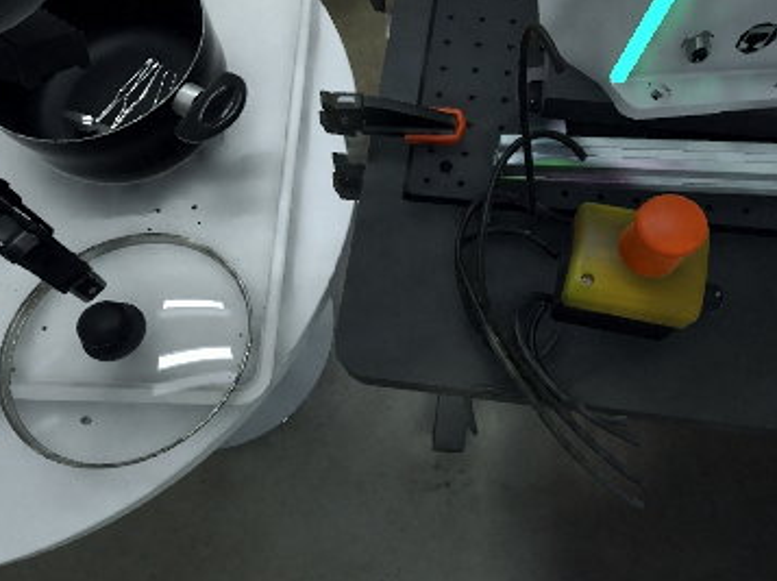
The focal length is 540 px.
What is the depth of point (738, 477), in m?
1.166
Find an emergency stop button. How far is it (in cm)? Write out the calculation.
Pixel: (656, 236)
Endpoints: (637, 211), (683, 256)
Size in pixels = √((683 - 637)² + (256 - 211)²) = 64 px
Real size ≈ 3.4 cm
Depth = focal length · real size / size in pixels = 540 · 3.4 / 64 = 28.7 cm
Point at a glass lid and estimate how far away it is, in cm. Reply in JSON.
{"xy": [77, 397], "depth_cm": 48.3}
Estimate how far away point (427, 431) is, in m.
1.219
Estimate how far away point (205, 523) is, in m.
1.185
